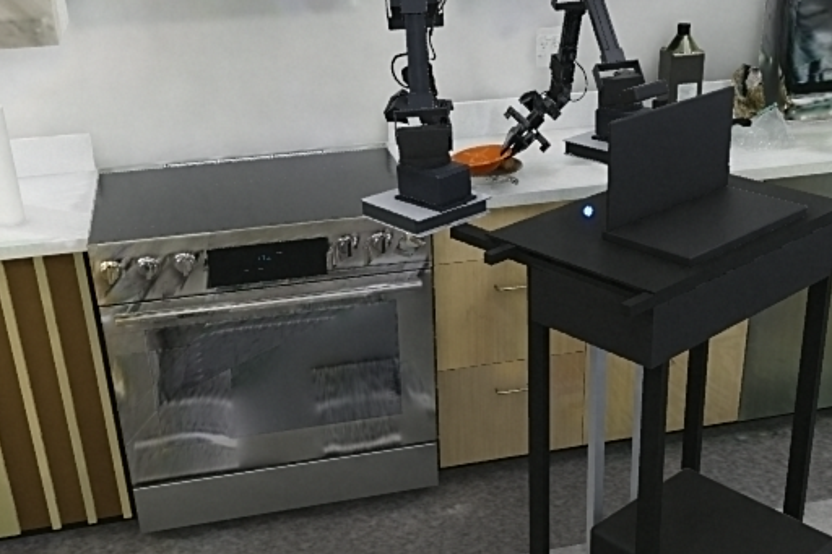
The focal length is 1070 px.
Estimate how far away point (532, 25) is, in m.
3.115
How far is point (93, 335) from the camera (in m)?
2.614
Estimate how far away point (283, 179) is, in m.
2.843
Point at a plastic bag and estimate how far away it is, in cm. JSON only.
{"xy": [771, 122], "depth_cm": 304.7}
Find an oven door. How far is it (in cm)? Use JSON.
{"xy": [325, 392], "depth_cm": 277.0}
